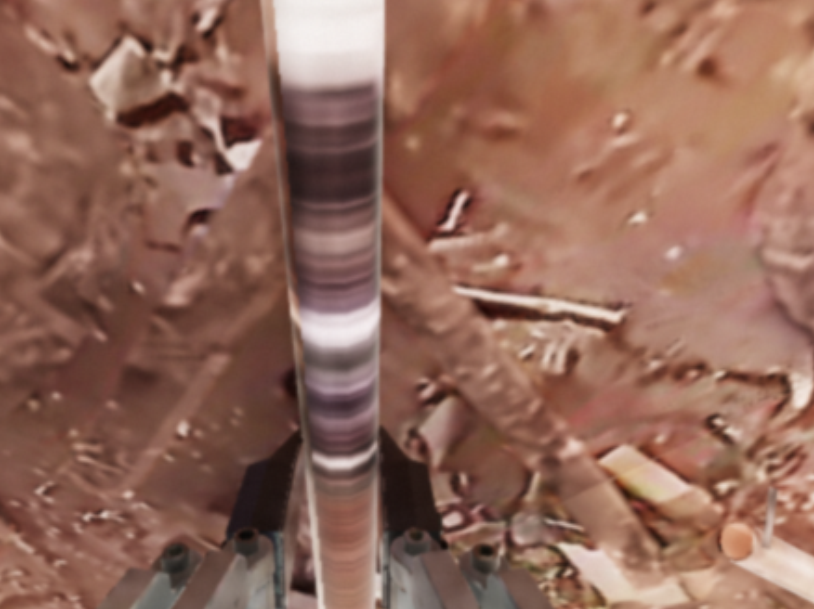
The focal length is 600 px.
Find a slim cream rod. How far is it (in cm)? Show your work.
Pixel: (792, 565)
Edges: (772, 580), (790, 546)
Size in the image = sqrt((790 - 772)**2 + (580 - 546)**2) = 38 px
True size ~ 1.7 cm
Distance = focal length * true size / size in the image = 600 * 1.7 / 38 = 26.8 cm
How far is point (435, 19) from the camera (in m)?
0.153
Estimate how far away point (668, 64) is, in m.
0.160
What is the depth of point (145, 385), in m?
0.227
